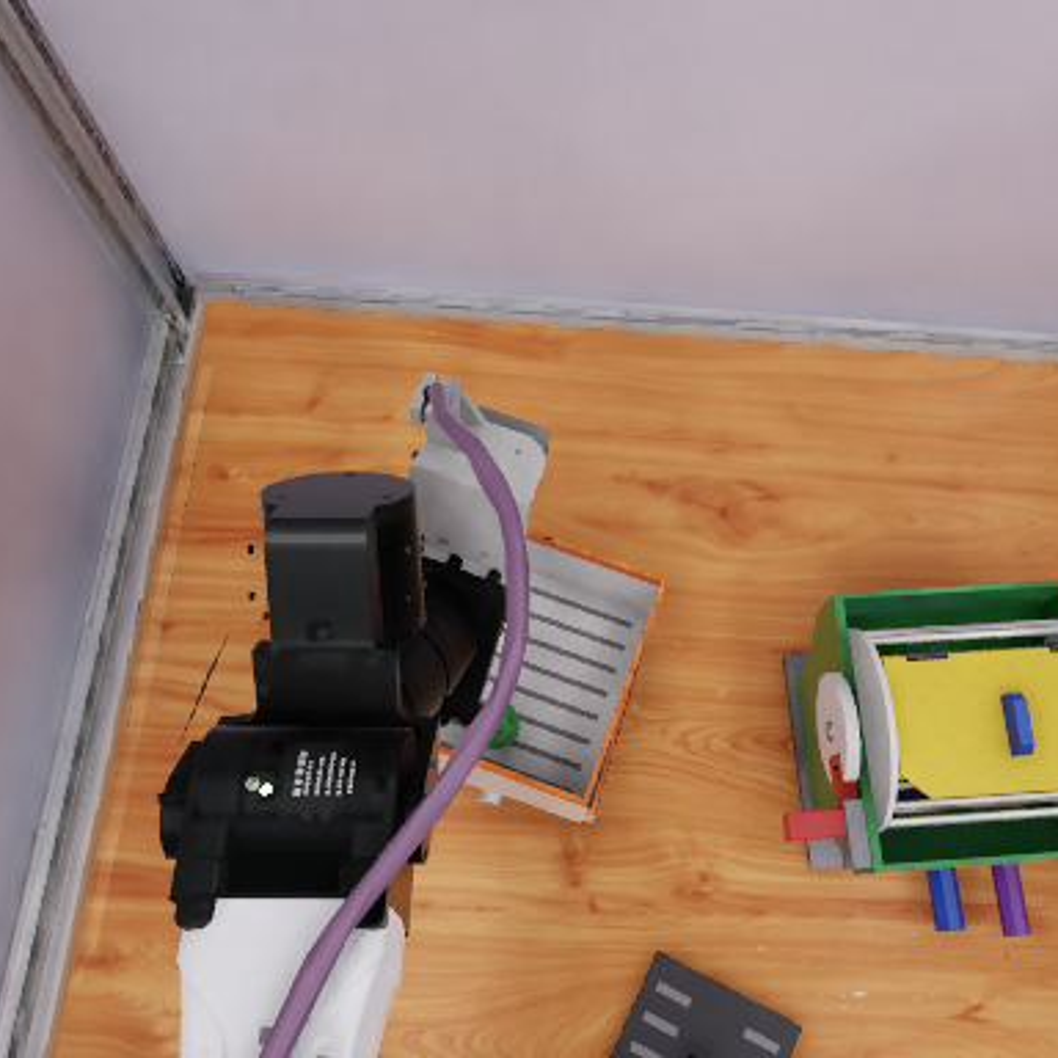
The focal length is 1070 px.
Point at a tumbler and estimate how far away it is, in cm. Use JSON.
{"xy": [990, 728], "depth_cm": 60.1}
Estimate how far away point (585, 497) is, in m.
0.838
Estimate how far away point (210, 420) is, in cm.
85.0
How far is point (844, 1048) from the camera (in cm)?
71.1
